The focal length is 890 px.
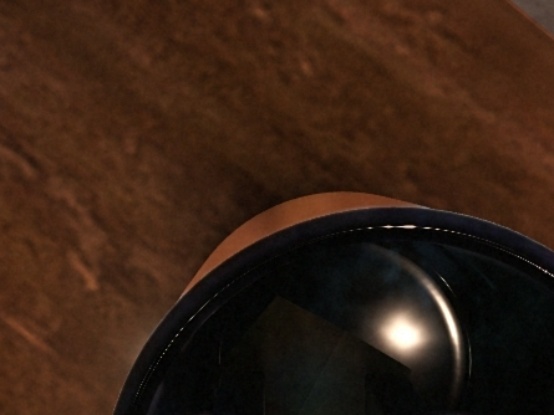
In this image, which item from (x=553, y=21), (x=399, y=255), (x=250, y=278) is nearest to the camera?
(x=250, y=278)

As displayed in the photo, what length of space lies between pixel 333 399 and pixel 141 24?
11.3cm

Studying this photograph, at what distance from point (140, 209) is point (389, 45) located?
7.3 centimetres

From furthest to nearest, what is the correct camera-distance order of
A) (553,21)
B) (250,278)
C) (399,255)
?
(553,21), (399,255), (250,278)

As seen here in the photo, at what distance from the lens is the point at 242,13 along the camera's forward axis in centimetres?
21.5

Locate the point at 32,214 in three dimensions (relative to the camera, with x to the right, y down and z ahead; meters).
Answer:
(-0.060, 0.002, 0.217)

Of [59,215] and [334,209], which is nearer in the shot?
[334,209]

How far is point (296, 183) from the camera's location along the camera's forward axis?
217 mm

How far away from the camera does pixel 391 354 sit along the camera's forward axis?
0.211 m

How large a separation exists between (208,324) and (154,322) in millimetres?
16

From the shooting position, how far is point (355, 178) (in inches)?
8.53

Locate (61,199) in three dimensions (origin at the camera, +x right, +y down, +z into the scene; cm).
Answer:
(-5.3, -0.2, 21.7)

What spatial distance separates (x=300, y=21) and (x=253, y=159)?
0.035 meters

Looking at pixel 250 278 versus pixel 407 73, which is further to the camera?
pixel 407 73

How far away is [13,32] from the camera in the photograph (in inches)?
8.47

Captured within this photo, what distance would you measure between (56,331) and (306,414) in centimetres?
9.8

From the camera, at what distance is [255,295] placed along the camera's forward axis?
0.210 m

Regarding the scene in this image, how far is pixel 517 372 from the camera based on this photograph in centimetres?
19.2

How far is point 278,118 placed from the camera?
216 millimetres

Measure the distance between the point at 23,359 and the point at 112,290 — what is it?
28 millimetres

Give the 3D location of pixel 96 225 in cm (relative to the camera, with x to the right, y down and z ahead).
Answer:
(-4.4, 0.4, 21.7)

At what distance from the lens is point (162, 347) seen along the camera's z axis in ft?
0.397
